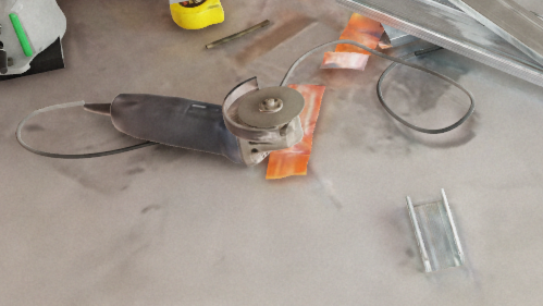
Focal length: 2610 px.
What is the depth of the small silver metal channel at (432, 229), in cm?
311.9
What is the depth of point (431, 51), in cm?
343.3
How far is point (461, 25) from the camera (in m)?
3.413
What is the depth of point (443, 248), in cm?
313.3
